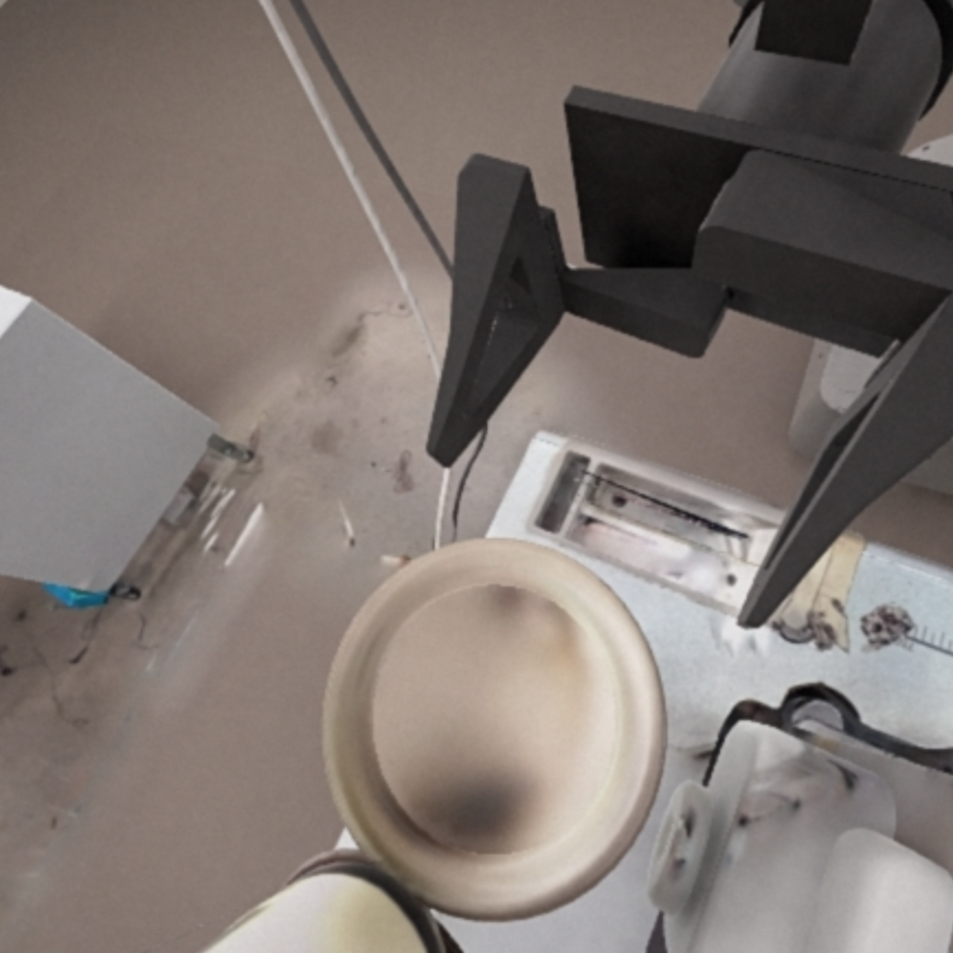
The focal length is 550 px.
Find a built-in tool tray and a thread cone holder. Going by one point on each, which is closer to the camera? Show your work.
Built-in tool tray: pixel (703, 554), depth ≈ 42.4 cm
Thread cone holder: pixel (468, 730), depth ≈ 20.7 cm
Comparison: 20.7 < 42.4
Closer to the camera: thread cone holder
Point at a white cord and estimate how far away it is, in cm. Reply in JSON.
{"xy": [282, 34], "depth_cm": 28.5}
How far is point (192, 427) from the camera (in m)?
1.309
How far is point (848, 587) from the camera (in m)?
0.383
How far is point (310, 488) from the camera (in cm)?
138.7
